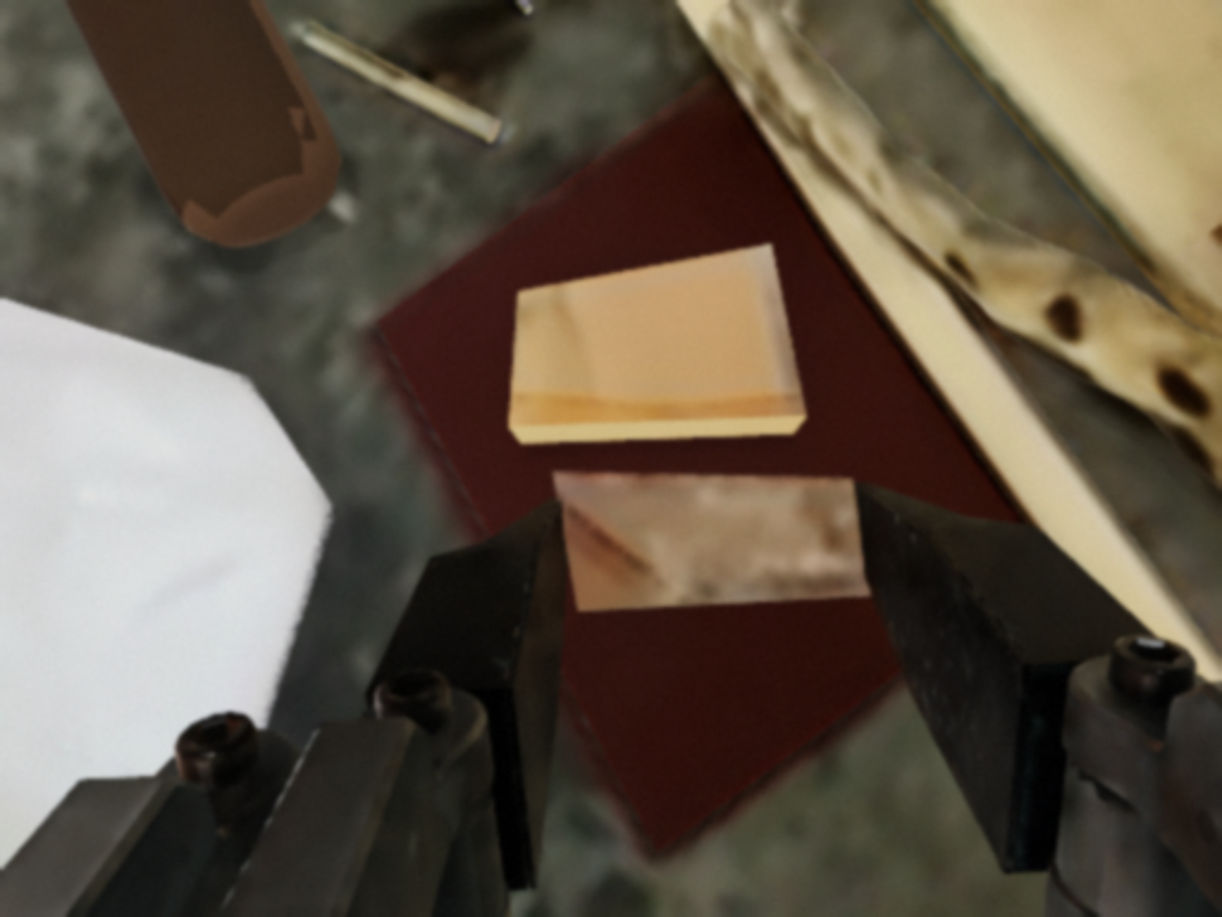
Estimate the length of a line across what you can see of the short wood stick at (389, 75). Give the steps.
True size ≈ 4.8 cm
Endpoints: (303, 30), (497, 133)
Size in pixels = sqrt((497 - 303)^2 + (133 - 30)^2) = 220 px
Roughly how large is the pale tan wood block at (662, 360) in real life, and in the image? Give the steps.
True size ≈ 5.0 cm
Endpoints: (511, 389), (789, 337)
Size in pixels = sqrt((789 - 511)^2 + (389 - 337)^2) = 283 px
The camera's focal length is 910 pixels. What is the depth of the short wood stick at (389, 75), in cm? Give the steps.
Distance = focal length * true size / size in pixels = 910 * 4.8 / 220 = 19.9 cm
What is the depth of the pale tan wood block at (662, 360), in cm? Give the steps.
Distance = focal length * true size / size in pixels = 910 * 5.0 / 283 = 16.1 cm
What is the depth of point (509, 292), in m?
0.183
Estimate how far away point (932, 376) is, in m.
0.171
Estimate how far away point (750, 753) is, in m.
0.166
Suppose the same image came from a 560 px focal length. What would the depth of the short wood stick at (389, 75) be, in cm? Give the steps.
Distance = focal length * true size / size in pixels = 560 * 4.8 / 220 = 12.2 cm
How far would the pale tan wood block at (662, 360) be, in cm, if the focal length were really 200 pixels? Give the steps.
Distance = focal length * true size / size in pixels = 200 * 5.0 / 283 = 3.5 cm
